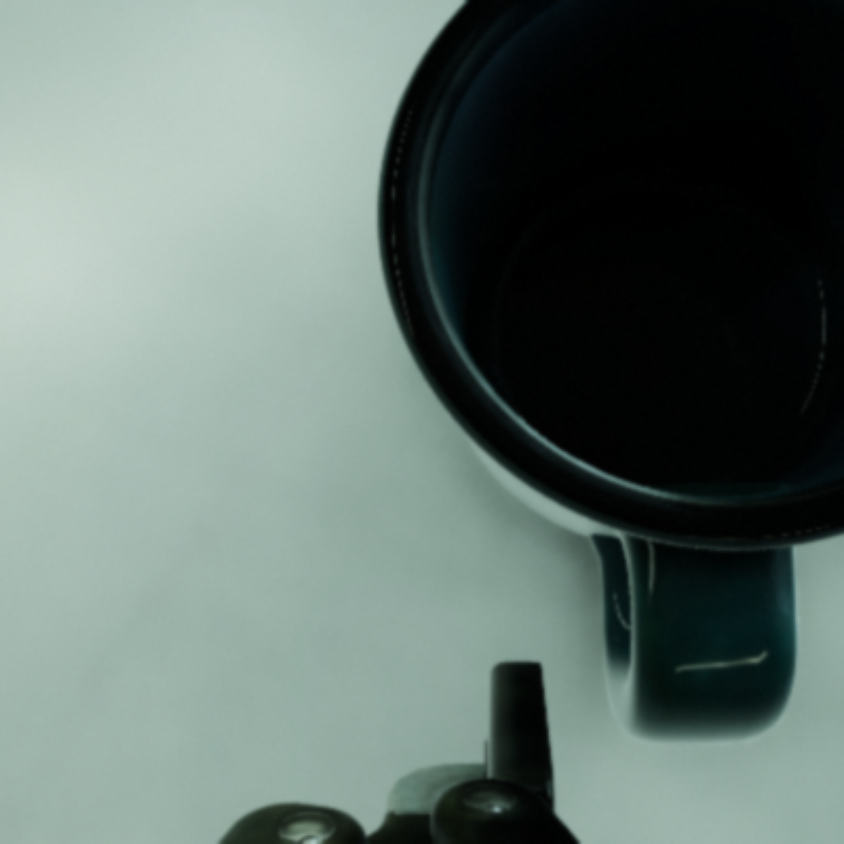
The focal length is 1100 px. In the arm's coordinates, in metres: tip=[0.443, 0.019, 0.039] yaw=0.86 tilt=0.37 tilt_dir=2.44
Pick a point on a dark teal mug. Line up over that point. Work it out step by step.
Dark teal mug: at (792, 307)
Going straight down, the gripper lands at: (707, 711)
Offset right in the image: about 0.032 m
Offset up in the image: about 0.083 m
Image right, in the arm's axes = (cos(yaw), sin(yaw)) = (cos(0.86), sin(0.86)) = (0.652, 0.758)
Image up, in the arm's axes = (-sin(yaw), cos(yaw)) = (-0.758, 0.652)
Move = offset right * image right + offset up * image up = 0.032 * (0.652, 0.758) + 0.083 * (-0.758, 0.652) = (-0.042, 0.078) m
Goal = tip + move = (0.443, 0.019) + (-0.042, 0.078) = (0.401, 0.097) m
Distance to move = sqrt((-0.042)^2 + 0.078^2) = 0.089 m
Already lined up (within 0.02 m)? 0.089 >= 0.02, so no
